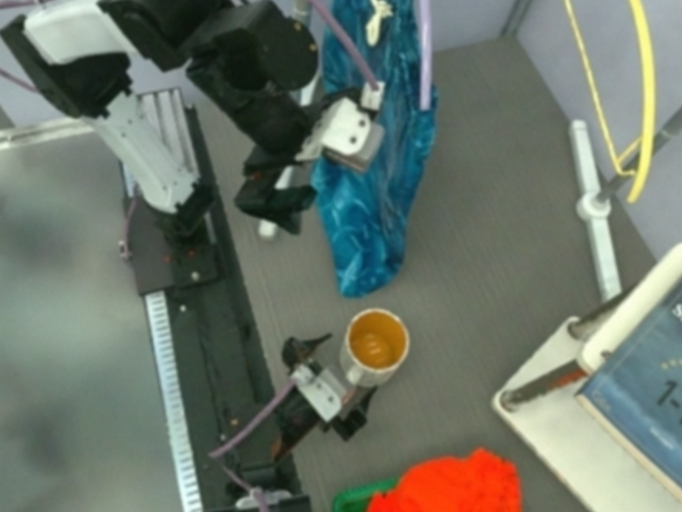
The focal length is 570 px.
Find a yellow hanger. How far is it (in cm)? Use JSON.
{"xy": [647, 76], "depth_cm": 61.5}
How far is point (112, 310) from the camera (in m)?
0.916
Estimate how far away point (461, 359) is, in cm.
91.8
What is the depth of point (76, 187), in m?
1.014
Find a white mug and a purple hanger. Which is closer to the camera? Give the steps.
White mug: at (376, 358), depth: about 90.4 cm
Purple hanger: at (424, 30), depth: about 63.4 cm
Compare the depths: 63.4 < 90.4
Closer to the camera: purple hanger
